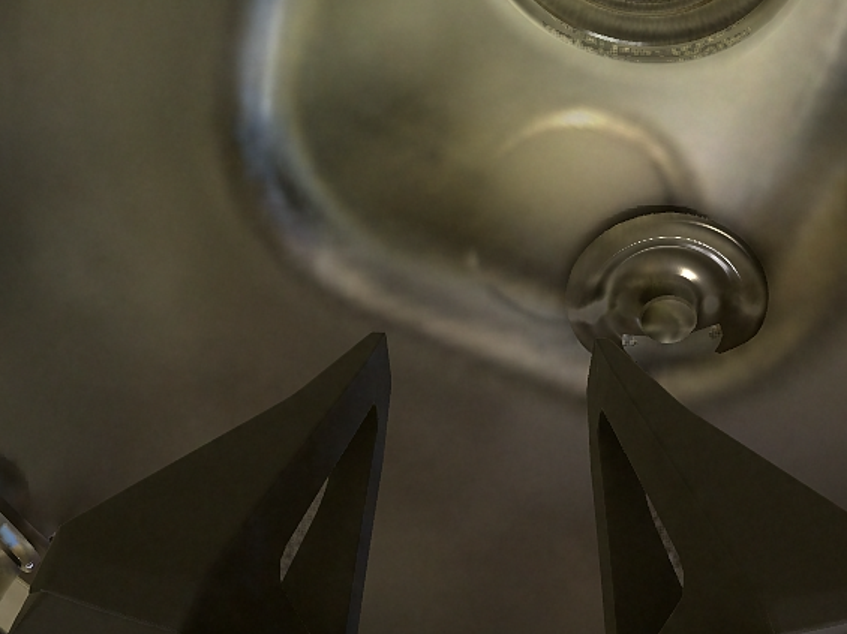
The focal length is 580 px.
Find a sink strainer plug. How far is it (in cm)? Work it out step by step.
Position in the image: (649, 285)
Opposite edges: (566, 287), (767, 280)
Size in the image = √((767 - 566)² + (287 - 280)²) = 201 px
Actual size ≈ 8.3 cm
Depth = focal length · actual size / size in the image = 580 · 8.3 / 201 = 24.0 cm
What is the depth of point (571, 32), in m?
0.20
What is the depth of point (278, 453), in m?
0.06
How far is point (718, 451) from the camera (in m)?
0.07
